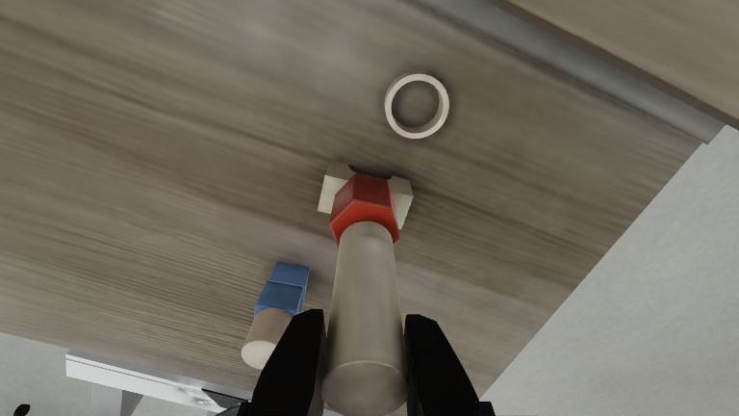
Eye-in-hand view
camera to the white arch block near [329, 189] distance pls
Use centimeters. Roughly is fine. 22cm
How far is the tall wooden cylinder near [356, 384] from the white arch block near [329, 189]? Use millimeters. 137mm
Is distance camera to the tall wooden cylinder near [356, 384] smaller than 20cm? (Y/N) Y
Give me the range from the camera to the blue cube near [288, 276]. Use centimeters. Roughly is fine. 27cm
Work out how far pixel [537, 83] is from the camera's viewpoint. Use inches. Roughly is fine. 9in
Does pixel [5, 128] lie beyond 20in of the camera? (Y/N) N
